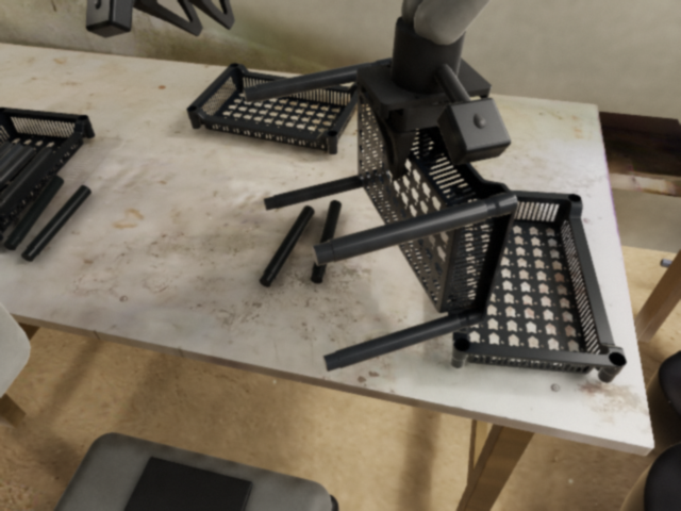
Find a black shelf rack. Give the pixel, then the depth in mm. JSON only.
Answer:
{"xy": [570, 211], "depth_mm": 662}

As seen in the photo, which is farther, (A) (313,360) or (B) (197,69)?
(B) (197,69)

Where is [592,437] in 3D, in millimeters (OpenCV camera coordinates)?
(243, 175, 503)

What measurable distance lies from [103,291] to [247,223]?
201 millimetres

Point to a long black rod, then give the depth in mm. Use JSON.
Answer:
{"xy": [335, 213], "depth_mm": 700}

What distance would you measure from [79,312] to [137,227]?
148 mm

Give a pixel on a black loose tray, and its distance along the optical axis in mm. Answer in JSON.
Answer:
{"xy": [75, 138], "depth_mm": 808}

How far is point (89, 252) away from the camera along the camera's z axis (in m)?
0.685

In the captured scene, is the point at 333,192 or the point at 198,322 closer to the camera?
the point at 198,322

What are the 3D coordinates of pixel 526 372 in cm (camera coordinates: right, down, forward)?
(19.6, 12.3, 55.0)

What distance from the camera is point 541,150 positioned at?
81.2 centimetres

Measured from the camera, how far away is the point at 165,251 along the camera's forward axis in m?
0.683

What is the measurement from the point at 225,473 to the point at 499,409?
593mm

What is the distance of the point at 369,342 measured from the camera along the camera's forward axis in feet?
1.619

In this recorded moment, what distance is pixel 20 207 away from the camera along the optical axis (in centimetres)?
73.6

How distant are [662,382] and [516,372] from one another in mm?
693

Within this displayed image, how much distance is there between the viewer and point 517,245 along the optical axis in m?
0.674

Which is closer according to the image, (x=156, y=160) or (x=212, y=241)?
(x=212, y=241)

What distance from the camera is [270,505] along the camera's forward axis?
88.8 cm

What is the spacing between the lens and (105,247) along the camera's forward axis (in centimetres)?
69.1
